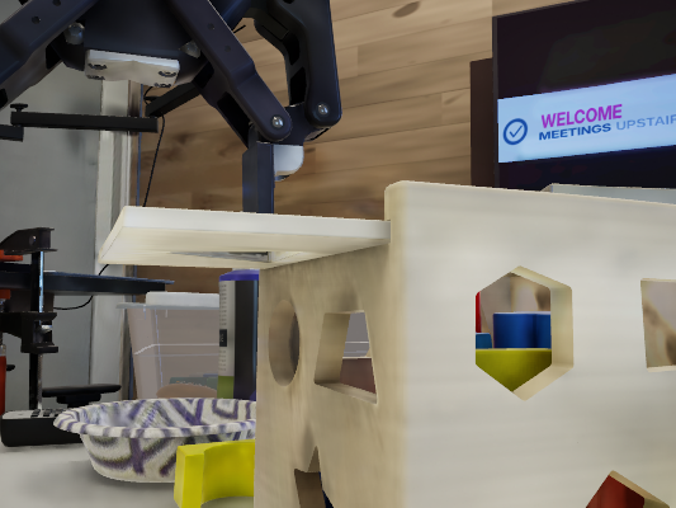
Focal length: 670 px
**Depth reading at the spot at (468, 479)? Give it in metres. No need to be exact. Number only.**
0.17

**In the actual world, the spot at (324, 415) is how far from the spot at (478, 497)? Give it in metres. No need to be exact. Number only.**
0.06

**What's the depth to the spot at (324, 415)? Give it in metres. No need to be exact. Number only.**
0.22

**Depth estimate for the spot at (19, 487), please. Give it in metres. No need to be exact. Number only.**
0.41

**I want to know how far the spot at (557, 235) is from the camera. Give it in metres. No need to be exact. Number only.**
0.19

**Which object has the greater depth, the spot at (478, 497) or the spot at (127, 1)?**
spot at (127, 1)

